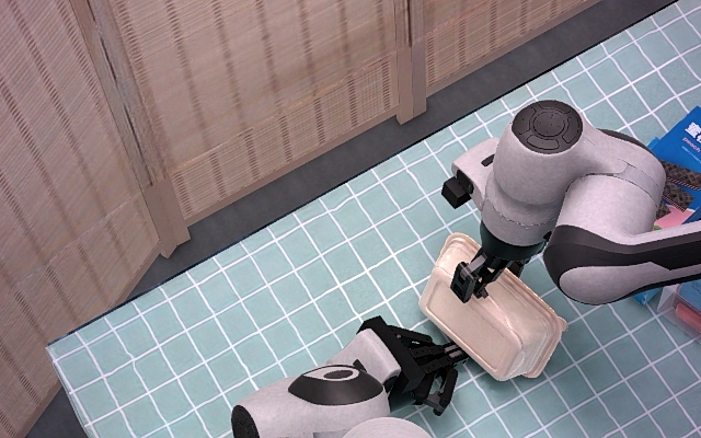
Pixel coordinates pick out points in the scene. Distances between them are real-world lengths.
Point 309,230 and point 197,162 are 0.68 metres apart.
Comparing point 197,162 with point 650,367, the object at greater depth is point 197,162.
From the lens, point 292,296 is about 2.18 metres away.
